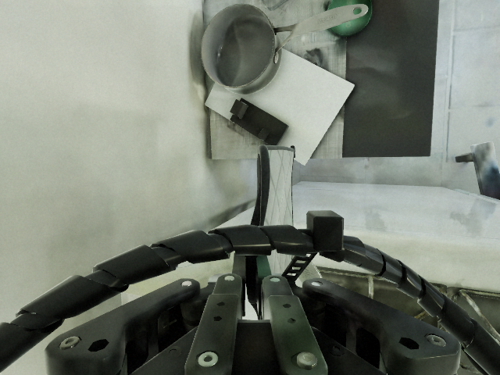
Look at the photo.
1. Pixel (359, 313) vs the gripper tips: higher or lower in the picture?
lower
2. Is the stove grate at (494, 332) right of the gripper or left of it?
right
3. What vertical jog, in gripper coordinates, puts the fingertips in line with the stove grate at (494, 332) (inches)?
down: 6.8
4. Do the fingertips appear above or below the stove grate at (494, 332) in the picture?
above
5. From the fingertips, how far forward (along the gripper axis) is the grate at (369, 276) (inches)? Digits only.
10.7
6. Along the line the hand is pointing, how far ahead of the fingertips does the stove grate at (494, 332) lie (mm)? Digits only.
192
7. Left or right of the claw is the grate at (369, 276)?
right
